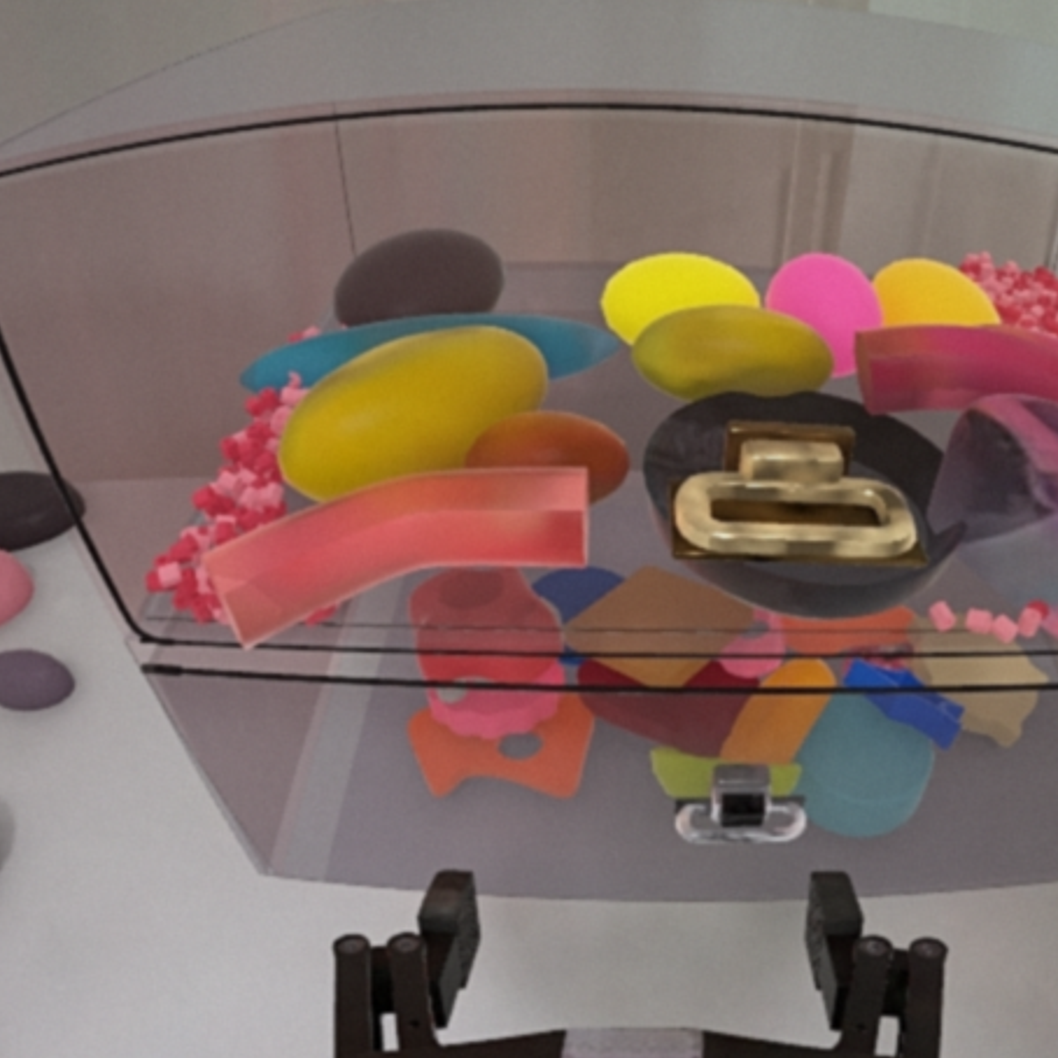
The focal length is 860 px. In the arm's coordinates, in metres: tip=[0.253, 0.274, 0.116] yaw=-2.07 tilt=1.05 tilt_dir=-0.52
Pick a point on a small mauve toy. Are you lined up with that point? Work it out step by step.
Small mauve toy: pixel (29, 690)
Spot straight below the gripper: (635, 1051)
Gap right in the image ~ -0.279 m
Gap up in the image ~ 0.120 m
Image right, in the arm's axes = (cos(yaw), sin(yaw)) = (cos(-2.07), sin(-2.07)) = (-0.479, -0.878)
Image up, in the arm's axes = (-sin(yaw), cos(yaw)) = (0.878, -0.479)
Move = gap right * image right + gap up * image up = -0.279 * (-0.479, -0.878) + 0.120 * (0.878, -0.479) = (0.239, 0.187) m
New position = tip + move = (0.253, 0.274) + (0.239, 0.187) = (0.492, 0.461) m
Distance to move = sqrt(0.239**2 + 0.187**2) = 0.303 m
Lined up (within 0.02 m)? 0.303 >= 0.02, so no
